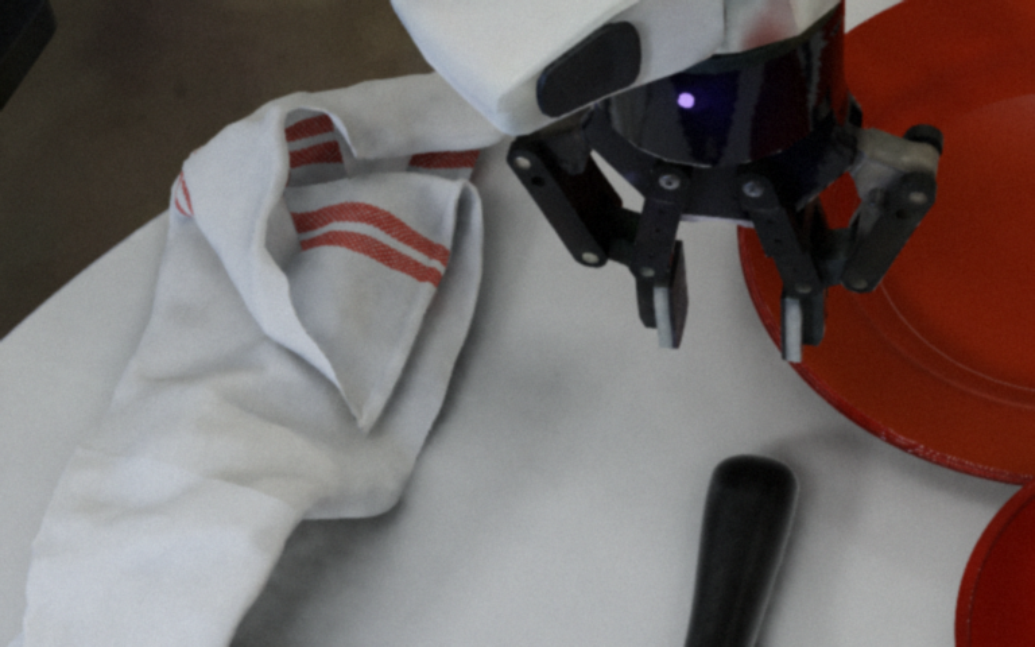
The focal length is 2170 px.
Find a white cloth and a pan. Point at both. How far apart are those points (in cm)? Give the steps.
White cloth: pixel (291, 299), depth ≈ 84.7 cm
Pan: pixel (744, 500), depth ≈ 78.4 cm
Gap across the image ≈ 18.5 cm
Depth gap = 84.7 - 78.4 = 6.3 cm
Total distance = √(gap across the image² + depth gap²) = √(18.5² + 6.3²) = 19.5 cm
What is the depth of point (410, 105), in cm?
89.3
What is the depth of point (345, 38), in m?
2.040
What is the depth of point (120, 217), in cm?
193.7
